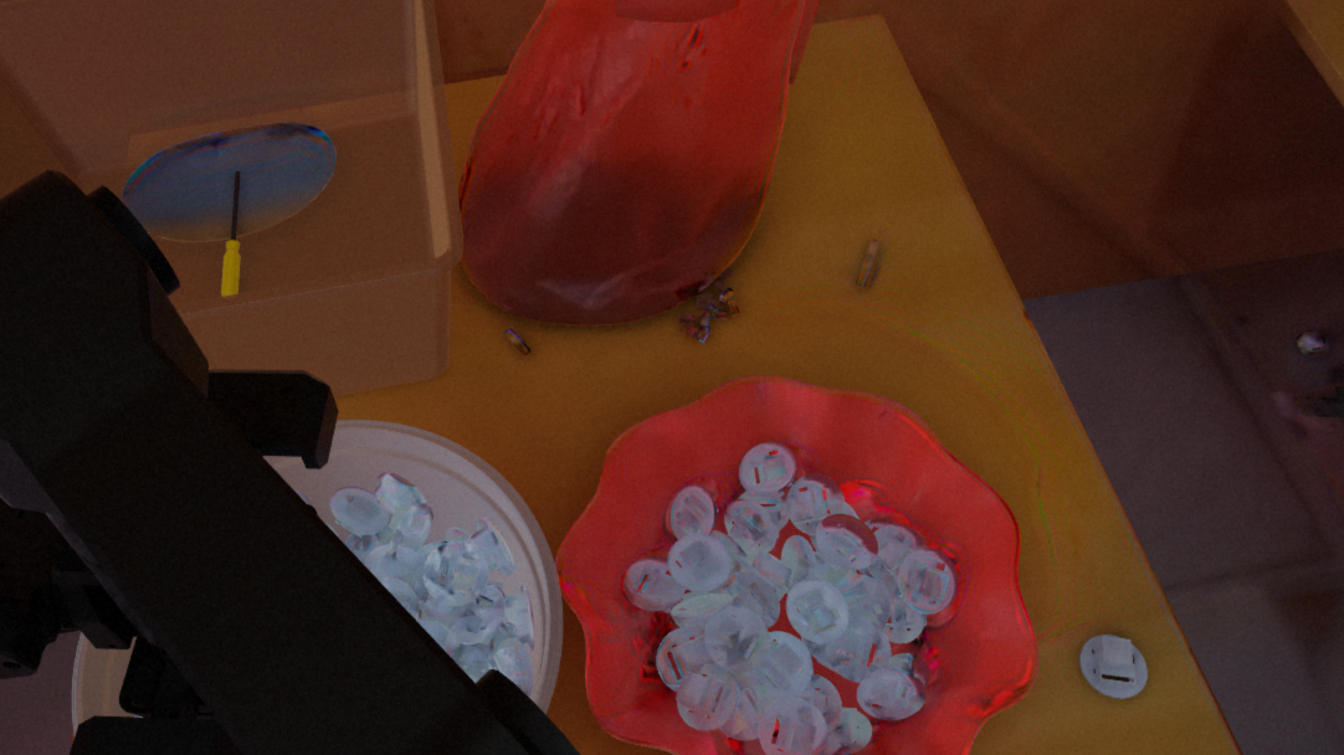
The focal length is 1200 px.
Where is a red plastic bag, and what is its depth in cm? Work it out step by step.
Position in the image: (610, 170)
Endpoints: (514, 56), (783, 127)
Apparent size = √((783 − 514)² + (127 − 56)²) = 278 px
True size ≈ 17.0 cm
Distance from the camera = focal length × true size ÷ apparent size = 1200 × 17.0 ÷ 278 = 73.4 cm
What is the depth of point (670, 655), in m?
0.642
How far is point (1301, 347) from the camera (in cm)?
129.2
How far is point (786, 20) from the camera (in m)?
0.662
